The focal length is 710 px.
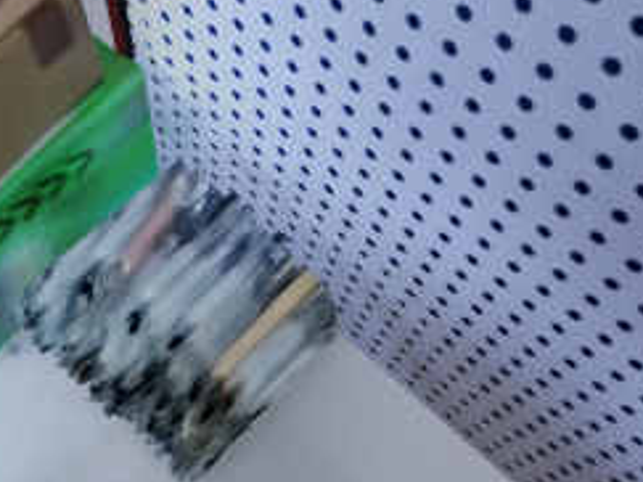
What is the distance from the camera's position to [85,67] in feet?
1.232

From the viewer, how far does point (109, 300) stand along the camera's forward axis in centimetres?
40.6

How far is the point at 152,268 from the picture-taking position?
1.370ft

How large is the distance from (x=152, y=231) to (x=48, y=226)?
6.0 centimetres

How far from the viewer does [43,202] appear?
40.2cm

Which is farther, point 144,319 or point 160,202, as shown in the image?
point 160,202

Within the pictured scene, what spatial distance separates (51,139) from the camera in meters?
0.385

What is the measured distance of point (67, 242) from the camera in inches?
17.73

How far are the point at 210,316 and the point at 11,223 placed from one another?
12.2 centimetres

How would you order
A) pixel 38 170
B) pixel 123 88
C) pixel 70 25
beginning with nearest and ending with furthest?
1. pixel 70 25
2. pixel 38 170
3. pixel 123 88

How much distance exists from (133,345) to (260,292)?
85mm

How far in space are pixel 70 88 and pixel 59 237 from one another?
0.105 m

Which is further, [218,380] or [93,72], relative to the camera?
[218,380]

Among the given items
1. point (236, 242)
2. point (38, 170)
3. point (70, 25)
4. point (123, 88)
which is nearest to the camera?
point (70, 25)

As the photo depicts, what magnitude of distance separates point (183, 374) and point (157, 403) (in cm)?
2.3

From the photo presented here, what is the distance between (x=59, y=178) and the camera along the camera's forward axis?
403mm

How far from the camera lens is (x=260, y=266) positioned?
431mm

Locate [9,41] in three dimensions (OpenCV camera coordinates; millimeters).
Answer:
(-140, -88, 321)

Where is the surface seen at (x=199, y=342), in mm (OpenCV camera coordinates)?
(-74, 62, 419)

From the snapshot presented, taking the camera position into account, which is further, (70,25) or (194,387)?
(194,387)

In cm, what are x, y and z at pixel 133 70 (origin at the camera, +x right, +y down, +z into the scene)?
(-10.9, -9.7, 41.3)

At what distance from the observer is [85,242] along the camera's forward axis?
0.421 meters

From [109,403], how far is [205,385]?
55 mm
